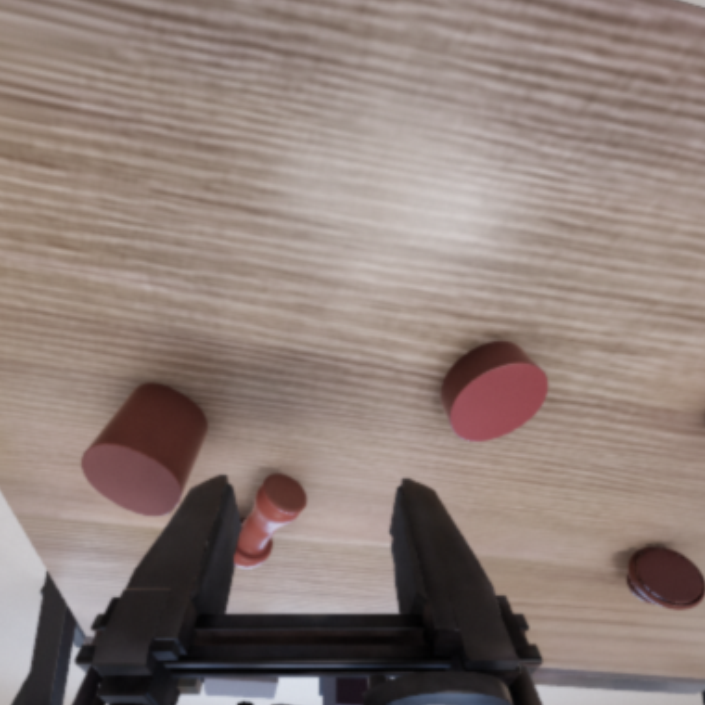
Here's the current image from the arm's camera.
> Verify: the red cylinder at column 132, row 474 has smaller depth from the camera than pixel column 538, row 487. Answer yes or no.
Yes.
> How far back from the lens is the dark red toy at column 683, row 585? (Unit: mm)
Somewhere near 197 millimeters.
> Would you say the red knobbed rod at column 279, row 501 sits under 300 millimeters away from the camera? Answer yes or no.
Yes.
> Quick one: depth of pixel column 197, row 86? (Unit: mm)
Looks like 111 millimeters.
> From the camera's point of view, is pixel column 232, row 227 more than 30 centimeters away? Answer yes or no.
No.
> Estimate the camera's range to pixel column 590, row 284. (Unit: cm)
Close to 14 centimeters.
